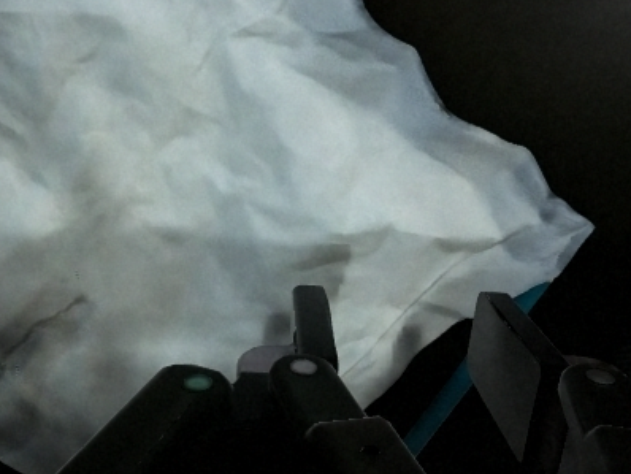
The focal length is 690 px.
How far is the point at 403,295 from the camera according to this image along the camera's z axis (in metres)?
0.218

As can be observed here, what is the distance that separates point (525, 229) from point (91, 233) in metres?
0.130

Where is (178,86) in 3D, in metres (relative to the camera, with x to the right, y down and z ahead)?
(-0.039, -0.042, 0.191)

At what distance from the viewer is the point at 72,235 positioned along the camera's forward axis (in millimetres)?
203

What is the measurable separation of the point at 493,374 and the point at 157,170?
0.361ft

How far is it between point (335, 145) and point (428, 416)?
4.16 inches

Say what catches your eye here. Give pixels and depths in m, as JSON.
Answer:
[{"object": "blue pencil", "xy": [463, 381], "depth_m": 0.238}]

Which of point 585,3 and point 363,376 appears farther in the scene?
point 363,376

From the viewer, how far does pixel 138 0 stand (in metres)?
0.181

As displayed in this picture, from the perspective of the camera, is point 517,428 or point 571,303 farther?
point 571,303

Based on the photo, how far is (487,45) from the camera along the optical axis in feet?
0.661

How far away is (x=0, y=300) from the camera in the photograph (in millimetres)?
205

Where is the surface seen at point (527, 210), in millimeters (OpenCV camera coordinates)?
(61, -8, 207)

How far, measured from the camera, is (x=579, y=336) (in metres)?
0.244

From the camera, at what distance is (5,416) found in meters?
0.230

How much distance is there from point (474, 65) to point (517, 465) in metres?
0.149

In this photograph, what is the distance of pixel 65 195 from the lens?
198 millimetres

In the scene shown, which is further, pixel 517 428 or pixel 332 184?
pixel 332 184
